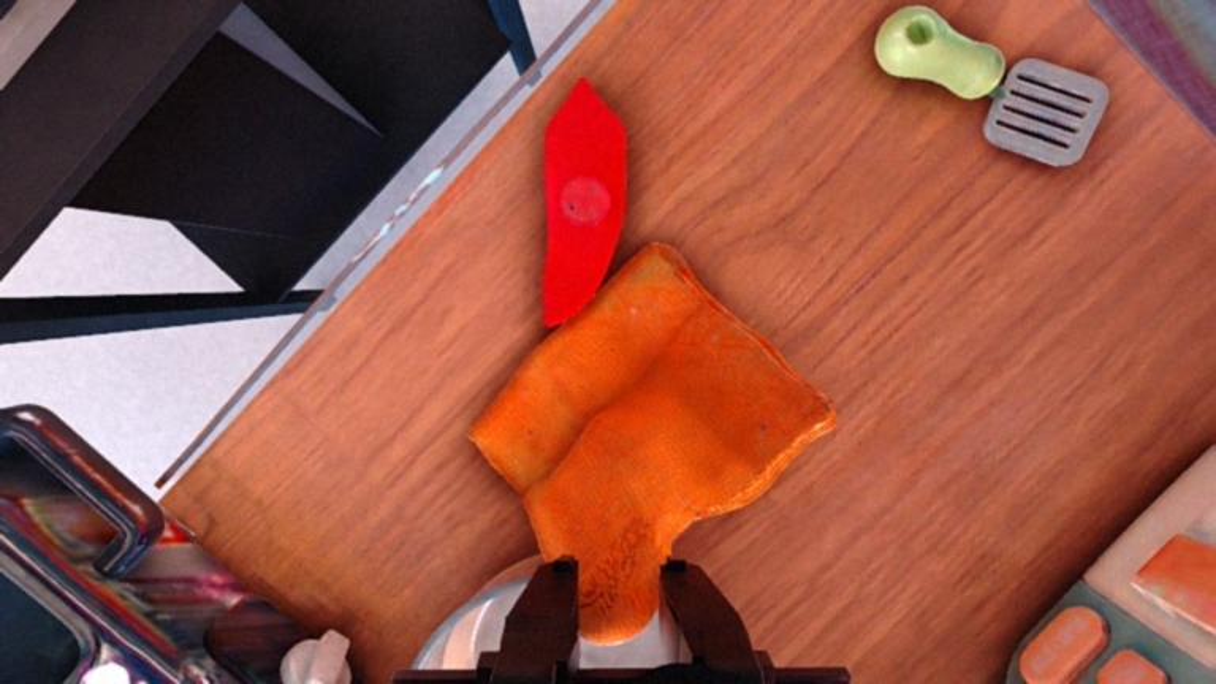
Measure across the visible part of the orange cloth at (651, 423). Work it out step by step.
Real span ≈ 10.4 cm
Endpoints: (538, 543), (745, 325)
Span in the image = √((745 − 538)² + (543 − 325)²) = 301 px
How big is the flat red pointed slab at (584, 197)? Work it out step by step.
Real span ≈ 8.0 cm
Endpoints: (583, 306), (586, 79)
Span in the image = √((586 − 583)² + (306 − 79)²) = 227 px
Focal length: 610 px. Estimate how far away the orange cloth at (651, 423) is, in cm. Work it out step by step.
Depth = focal length × real span / span in the image = 610 × 10.4 / 301 = 21.1 cm
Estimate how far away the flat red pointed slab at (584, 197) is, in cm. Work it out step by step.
Depth = focal length × real span / span in the image = 610 × 8.0 / 227 = 21.5 cm
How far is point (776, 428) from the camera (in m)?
0.195
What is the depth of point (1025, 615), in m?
0.255
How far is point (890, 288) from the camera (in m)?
0.242
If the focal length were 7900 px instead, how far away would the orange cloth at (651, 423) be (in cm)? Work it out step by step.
Depth = focal length × real span / span in the image = 7900 × 10.4 / 301 = 273.0 cm
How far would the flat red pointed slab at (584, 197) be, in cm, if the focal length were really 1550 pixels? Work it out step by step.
Depth = focal length × real span / span in the image = 1550 × 8.0 / 227 = 54.6 cm
